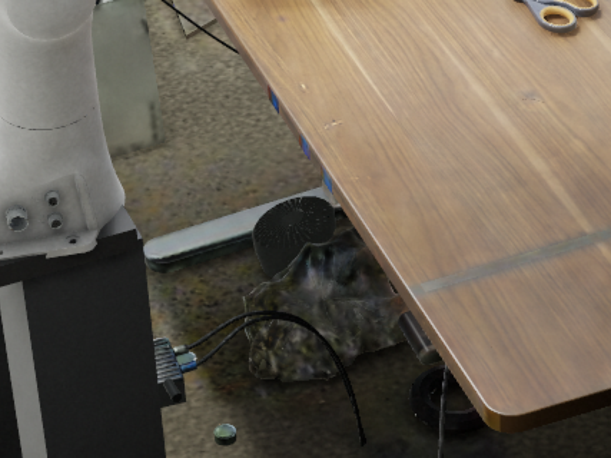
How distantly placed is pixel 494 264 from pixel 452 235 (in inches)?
2.65

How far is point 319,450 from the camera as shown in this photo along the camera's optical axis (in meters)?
3.986

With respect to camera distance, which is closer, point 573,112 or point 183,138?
point 573,112

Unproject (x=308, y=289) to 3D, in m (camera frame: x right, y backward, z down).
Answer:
(0.004, -4.174, 0.093)

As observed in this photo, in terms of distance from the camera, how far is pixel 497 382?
2.777 meters

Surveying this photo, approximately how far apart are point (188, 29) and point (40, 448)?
1.810m

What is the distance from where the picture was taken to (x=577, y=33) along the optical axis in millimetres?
3267

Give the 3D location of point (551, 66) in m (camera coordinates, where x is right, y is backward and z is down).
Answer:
(0.290, -3.215, -0.191)

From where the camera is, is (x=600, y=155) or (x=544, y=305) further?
(x=600, y=155)

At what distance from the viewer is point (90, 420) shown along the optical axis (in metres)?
3.120

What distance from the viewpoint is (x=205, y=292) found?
4286 mm

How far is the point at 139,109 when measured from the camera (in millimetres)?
4548

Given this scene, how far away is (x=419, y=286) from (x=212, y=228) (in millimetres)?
1489

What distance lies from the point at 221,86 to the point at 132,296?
1.721 metres

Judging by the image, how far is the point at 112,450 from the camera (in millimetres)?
3159

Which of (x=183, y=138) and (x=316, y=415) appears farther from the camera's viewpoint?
(x=183, y=138)

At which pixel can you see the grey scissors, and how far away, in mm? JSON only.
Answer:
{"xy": [534, 7], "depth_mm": 3294}

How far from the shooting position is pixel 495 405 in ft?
9.022
